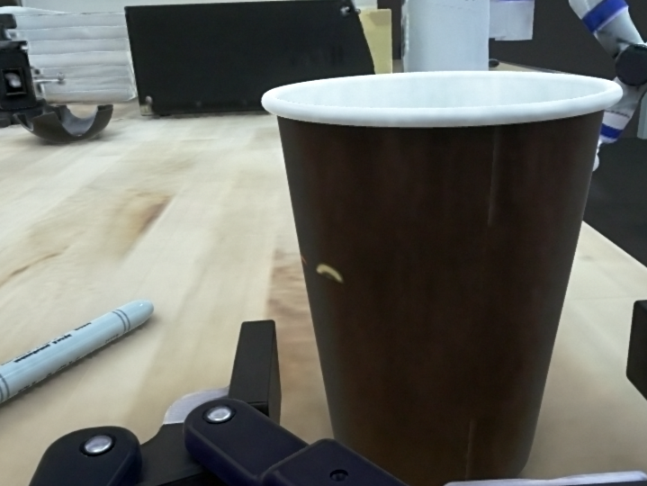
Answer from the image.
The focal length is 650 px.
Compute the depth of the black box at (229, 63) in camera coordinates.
91.2 cm, roughly.
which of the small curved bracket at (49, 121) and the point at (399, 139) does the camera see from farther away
That would be the small curved bracket at (49, 121).
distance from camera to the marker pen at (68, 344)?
Its depth is about 25.5 cm.
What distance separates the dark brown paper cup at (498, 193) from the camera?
It's roughly 13.5 cm from the lens.
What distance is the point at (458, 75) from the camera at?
Estimated at 20.3 cm.
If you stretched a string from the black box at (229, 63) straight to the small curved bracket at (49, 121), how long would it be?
Roughly 27.3 cm.
